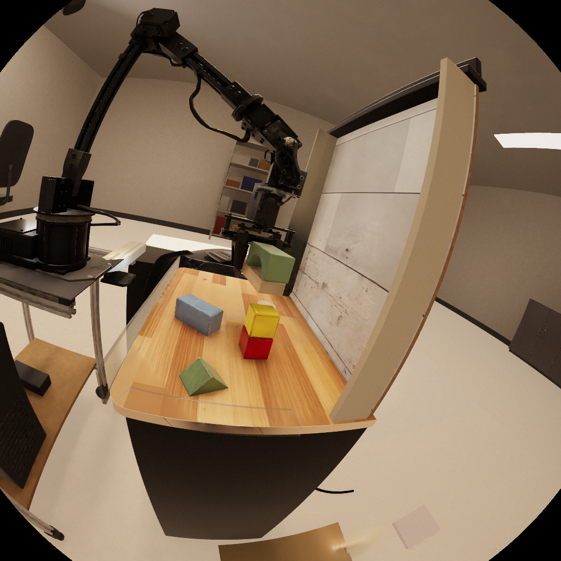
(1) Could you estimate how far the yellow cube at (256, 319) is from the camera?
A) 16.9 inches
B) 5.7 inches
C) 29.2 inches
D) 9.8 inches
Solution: D) 9.8 inches
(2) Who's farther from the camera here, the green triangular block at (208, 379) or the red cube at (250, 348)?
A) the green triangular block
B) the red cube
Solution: B) the red cube
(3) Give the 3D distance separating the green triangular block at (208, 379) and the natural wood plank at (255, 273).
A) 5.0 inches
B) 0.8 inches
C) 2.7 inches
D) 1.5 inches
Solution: A) 5.0 inches
